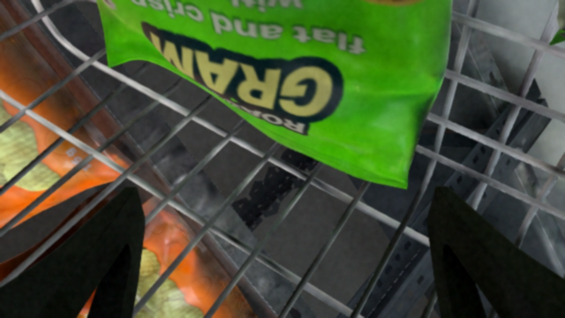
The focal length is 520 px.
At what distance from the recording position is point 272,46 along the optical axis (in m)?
0.17

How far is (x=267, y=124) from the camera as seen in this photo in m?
0.23

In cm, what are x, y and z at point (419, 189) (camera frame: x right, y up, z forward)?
(6.4, -1.4, 24.4)

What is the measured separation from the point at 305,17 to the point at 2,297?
111 millimetres

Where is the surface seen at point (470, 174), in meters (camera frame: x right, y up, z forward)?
(0.081, -0.007, 0.224)

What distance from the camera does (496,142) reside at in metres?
0.20

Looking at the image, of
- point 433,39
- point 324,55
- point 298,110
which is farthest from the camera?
point 298,110

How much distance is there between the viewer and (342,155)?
0.23m

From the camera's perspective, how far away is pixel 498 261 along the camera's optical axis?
100 mm

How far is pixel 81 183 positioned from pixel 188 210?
0.796ft

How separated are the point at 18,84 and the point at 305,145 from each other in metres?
0.28

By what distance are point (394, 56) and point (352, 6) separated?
2.2cm

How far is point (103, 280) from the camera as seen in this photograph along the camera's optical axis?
127 mm

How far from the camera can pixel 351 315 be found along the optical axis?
215 mm

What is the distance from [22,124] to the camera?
1.340ft

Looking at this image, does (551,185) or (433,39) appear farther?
(551,185)

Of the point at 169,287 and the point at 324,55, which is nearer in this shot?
the point at 324,55
